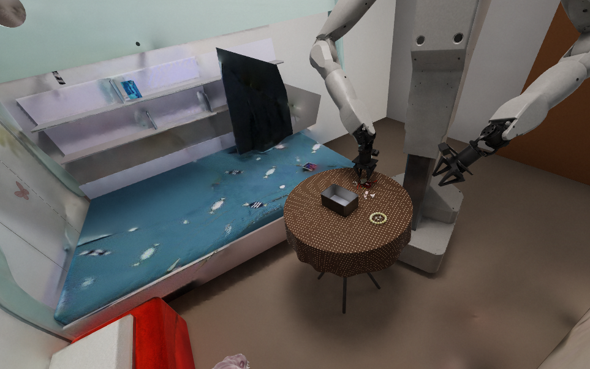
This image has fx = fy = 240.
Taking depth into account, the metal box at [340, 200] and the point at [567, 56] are 0.91m apart.
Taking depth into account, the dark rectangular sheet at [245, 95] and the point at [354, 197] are 1.30m apart.
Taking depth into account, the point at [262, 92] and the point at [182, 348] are 1.81m apart.
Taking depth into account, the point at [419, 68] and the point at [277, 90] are 1.26m apart.
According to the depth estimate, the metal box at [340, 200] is 1.11m from the camera.
